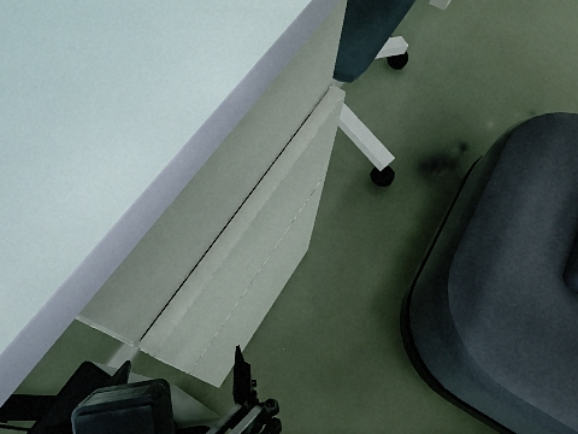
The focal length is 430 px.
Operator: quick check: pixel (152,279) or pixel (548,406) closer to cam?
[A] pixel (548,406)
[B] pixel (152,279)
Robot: B
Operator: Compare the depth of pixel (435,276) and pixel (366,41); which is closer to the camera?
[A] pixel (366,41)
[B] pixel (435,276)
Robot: A
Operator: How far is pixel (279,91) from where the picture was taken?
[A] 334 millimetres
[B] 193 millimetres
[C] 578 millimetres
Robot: A
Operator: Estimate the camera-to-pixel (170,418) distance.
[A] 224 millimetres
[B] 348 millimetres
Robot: A
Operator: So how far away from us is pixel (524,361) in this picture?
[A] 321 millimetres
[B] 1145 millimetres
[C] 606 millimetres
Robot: C
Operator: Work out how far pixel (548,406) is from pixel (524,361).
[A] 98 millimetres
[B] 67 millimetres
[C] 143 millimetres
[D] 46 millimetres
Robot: B
